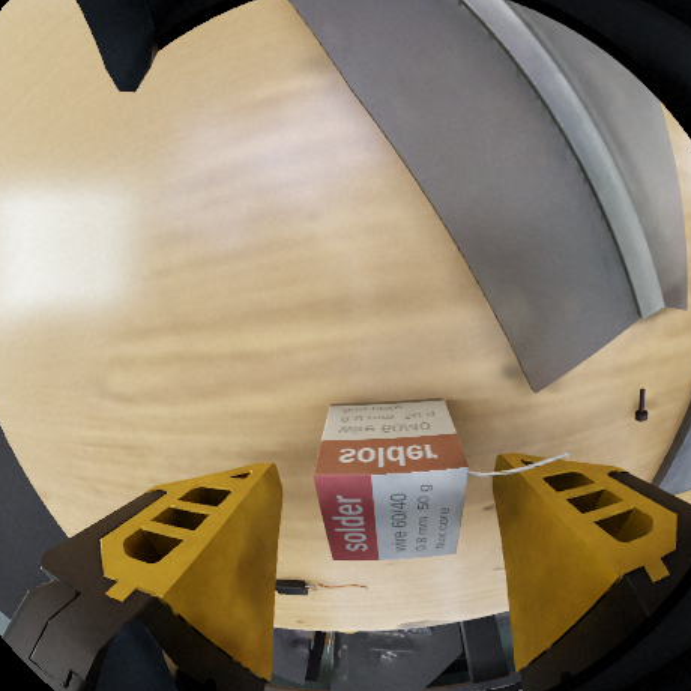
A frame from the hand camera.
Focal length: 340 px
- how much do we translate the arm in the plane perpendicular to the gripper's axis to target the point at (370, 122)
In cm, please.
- left 1 centimetre; up 10 centimetres
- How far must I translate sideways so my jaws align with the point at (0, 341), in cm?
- left 21 centimetres
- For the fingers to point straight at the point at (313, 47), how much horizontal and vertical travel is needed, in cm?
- left 2 centimetres; up 12 centimetres
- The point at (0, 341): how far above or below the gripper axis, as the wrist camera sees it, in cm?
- up 3 centimetres
